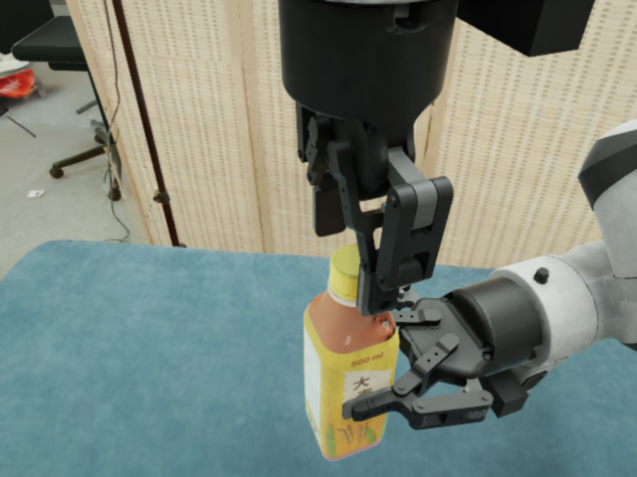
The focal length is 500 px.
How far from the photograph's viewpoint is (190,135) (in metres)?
1.499

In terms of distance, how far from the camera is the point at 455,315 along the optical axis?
16.35 inches

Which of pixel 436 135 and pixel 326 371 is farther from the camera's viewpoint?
pixel 436 135

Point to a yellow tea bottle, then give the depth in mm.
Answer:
(335, 371), 328 mm

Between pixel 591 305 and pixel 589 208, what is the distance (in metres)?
0.921

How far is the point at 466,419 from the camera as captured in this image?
1.193 ft

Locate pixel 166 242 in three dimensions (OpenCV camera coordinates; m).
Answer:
(-0.571, 0.017, 1.864)

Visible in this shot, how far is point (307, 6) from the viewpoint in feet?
0.604

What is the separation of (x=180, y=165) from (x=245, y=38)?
1.690ft

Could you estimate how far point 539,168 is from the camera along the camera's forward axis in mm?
1194

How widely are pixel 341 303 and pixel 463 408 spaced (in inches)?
4.95

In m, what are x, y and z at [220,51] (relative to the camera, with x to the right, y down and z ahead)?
(-0.256, -0.489, 1.292)

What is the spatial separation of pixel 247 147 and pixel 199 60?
0.889 ft

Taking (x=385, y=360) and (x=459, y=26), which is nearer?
(x=385, y=360)

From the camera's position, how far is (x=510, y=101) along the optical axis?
1134 mm

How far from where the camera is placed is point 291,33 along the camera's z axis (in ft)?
0.650

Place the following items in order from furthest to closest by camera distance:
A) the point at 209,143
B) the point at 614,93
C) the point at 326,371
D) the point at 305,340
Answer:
the point at 209,143, the point at 614,93, the point at 305,340, the point at 326,371

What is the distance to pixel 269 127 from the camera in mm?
1389
